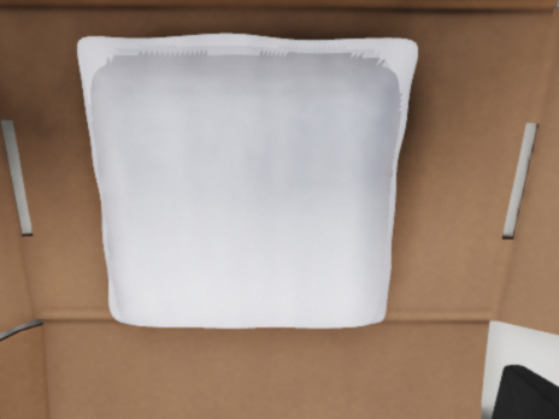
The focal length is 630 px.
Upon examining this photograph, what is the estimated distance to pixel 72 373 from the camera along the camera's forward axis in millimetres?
205

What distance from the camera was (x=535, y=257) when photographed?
19.3 centimetres

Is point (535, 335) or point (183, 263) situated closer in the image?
point (183, 263)

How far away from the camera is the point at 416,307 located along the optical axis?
0.668 ft

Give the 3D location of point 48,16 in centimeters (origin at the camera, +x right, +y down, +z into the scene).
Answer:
(-5.9, -4.9, 15.8)

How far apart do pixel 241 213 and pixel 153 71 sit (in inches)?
1.61

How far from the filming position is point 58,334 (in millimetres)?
203

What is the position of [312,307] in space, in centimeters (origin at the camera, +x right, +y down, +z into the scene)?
(0.9, 2.7, 17.5)

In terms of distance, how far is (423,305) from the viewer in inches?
8.00

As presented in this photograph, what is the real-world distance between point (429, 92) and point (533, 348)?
0.10 metres

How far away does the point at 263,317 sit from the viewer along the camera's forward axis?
0.581 feet

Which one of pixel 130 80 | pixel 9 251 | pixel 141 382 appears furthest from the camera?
pixel 141 382

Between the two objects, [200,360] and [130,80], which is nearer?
[130,80]

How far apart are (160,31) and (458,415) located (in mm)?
156

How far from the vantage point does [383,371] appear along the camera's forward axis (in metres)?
0.21

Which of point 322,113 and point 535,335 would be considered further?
point 535,335

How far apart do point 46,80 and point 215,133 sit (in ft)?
0.17

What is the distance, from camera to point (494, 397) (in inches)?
8.89

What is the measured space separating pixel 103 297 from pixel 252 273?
59 mm

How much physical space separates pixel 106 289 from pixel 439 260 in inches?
4.12

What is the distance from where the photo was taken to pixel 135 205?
6.26 inches

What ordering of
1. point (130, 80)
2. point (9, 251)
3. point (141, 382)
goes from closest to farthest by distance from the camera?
point (130, 80) < point (9, 251) < point (141, 382)

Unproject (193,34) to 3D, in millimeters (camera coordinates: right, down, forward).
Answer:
(-22, -45, 162)
